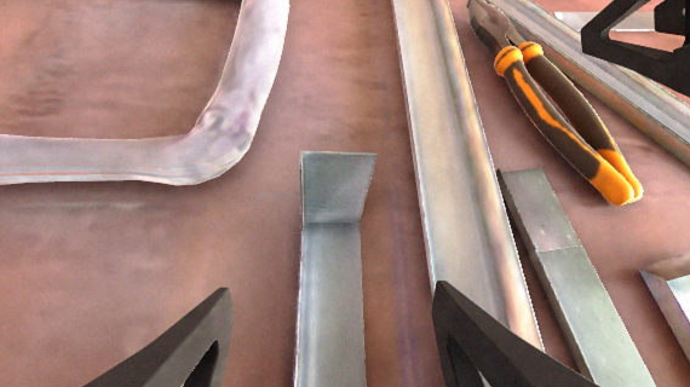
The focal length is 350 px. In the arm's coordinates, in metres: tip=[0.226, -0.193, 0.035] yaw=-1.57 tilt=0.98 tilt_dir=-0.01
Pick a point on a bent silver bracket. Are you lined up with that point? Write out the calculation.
Bent silver bracket: at (322, 226)
Where the gripper would land, going straight down: (331, 332)
Error right in the picture ≈ -0.005 m
Error up in the picture ≈ 0.060 m
Picture right, in the arm's axes = (cos(yaw), sin(yaw)) = (cos(-1.57), sin(-1.57)) = (0.001, -1.000)
Picture up, in the arm's axes = (-sin(yaw), cos(yaw)) = (1.000, 0.001)
Move = error right × picture right + error up × picture up = -0.005 × (0.001, -1.000) + 0.060 × (1.000, 0.001) = (0.060, 0.005) m
Goal = tip + move = (0.226, -0.193) + (0.060, 0.005) = (0.286, -0.188) m
Length of the move = √(0.060² + 0.005²) = 0.060 m
Lined up (within 0.02 m)? 0.060 ≥ 0.02, so no
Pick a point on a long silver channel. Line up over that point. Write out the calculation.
Long silver channel: at (443, 109)
Where the gripper would land, going straight down: (331, 332)
Error right in the picture ≈ 0.085 m
Error up in the picture ≈ 0.156 m
Picture right, in the arm's axes = (cos(yaw), sin(yaw)) = (cos(-1.57), sin(-1.57)) = (0.001, -1.000)
Picture up, in the arm's axes = (-sin(yaw), cos(yaw)) = (1.000, 0.001)
Move = error right × picture right + error up × picture up = 0.085 × (0.001, -1.000) + 0.156 × (1.000, 0.001) = (0.156, -0.085) m
Goal = tip + move = (0.226, -0.193) + (0.156, -0.085) = (0.382, -0.278) m
Length of the move = √(0.156² + (-0.085)²) = 0.178 m
Lined up to begin with (within 0.02 m)? 0.178 ≥ 0.02, so no
